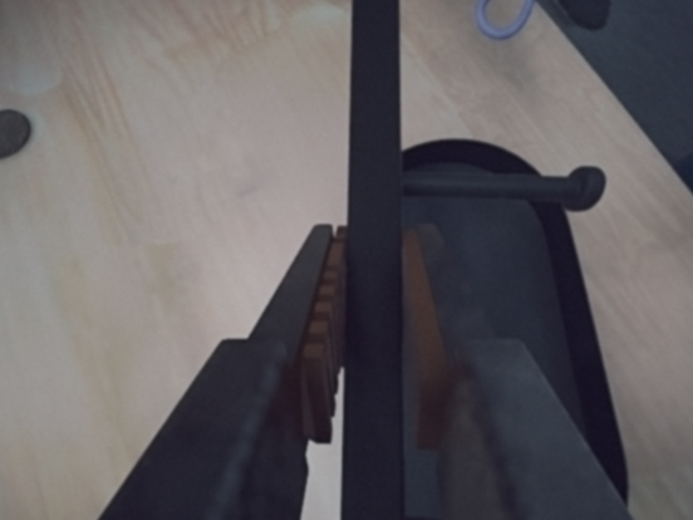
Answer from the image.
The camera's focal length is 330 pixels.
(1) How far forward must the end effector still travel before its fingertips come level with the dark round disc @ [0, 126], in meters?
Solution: ~0.261 meters
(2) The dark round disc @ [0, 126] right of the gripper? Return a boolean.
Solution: false
